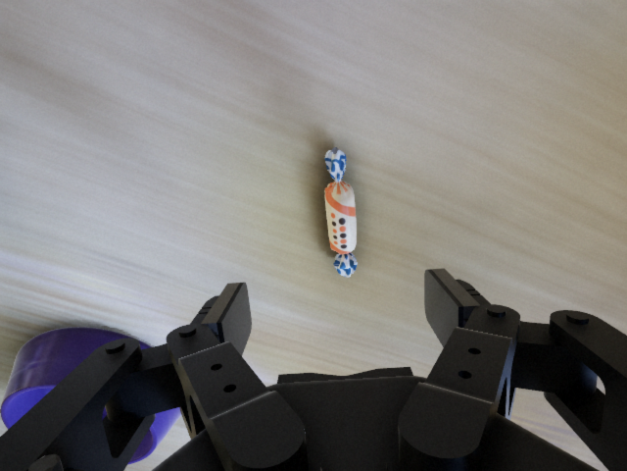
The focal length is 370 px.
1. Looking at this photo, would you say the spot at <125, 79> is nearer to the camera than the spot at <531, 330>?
No.
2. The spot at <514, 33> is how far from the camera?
148mm.
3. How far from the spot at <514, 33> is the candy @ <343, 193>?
93mm.
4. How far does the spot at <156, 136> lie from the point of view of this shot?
173mm.
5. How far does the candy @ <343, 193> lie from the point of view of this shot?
172mm.
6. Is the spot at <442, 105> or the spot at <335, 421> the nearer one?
The spot at <335, 421>.
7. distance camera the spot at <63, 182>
187mm.
